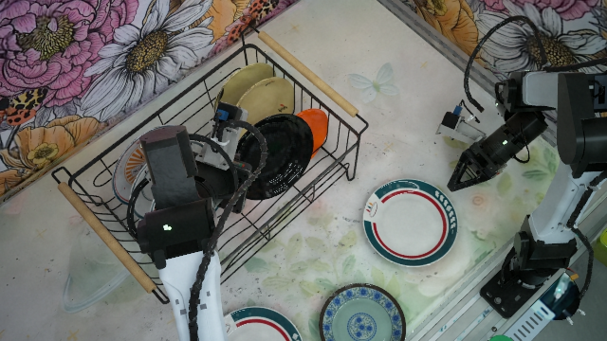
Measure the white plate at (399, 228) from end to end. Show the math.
Physical span ≈ 17.8 cm
Opposite edges: (363, 222), (458, 222)
Apparent span = 458 - 363 = 95 px
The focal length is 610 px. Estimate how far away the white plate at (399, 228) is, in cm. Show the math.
Depth = focal length * physical span / apparent span = 610 * 17.8 / 95 = 114.3 cm
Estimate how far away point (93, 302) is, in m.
1.118
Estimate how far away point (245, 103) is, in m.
1.173
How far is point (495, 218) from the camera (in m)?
1.174
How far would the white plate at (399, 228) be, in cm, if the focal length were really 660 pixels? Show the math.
Depth = focal length * physical span / apparent span = 660 * 17.8 / 95 = 123.7 cm
